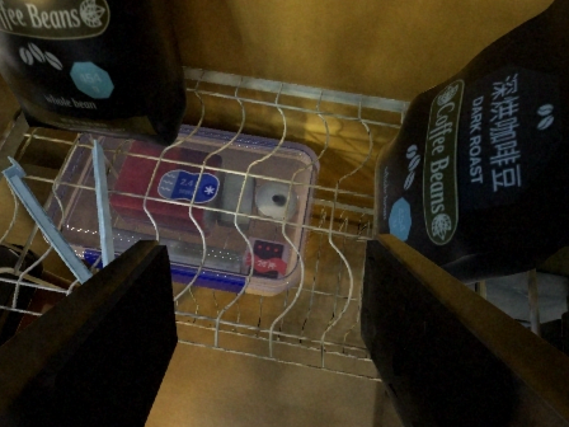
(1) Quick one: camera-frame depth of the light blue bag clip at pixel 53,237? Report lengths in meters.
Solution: I'd estimate 0.256 m.
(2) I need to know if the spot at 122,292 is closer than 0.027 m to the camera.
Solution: No
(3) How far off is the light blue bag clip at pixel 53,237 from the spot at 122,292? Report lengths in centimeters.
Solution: Somewhere around 24.8 cm.
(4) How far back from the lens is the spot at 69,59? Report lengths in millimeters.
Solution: The camera is 240 mm from the spot at 69,59.
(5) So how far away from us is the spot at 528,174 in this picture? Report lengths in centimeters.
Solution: 15.2 cm or so.
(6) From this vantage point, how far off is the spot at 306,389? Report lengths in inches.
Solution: Depth: 18.9 in.
